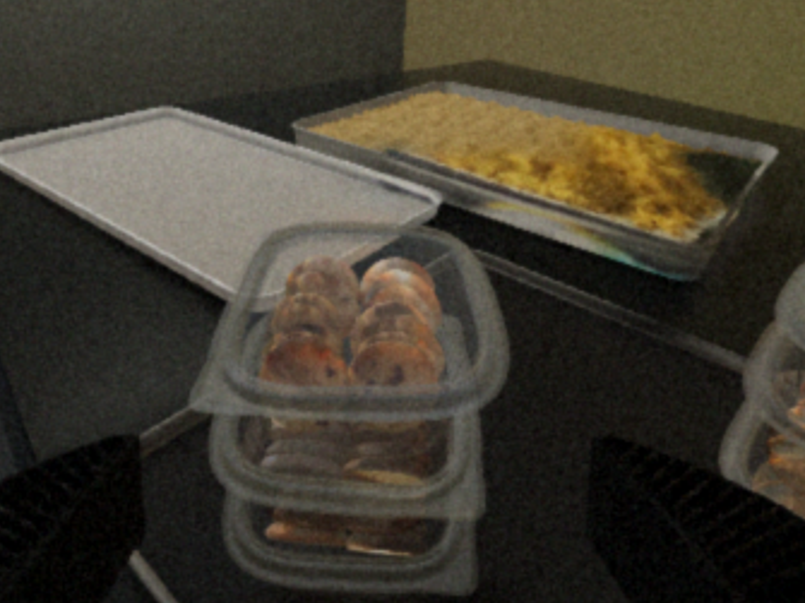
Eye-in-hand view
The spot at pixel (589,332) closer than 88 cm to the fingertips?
yep
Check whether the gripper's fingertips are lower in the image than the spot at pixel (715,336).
yep
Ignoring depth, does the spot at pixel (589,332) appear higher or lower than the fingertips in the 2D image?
higher
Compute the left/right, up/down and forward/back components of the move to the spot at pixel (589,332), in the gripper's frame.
19.7 cm to the right, 7.9 cm down, 33.2 cm forward
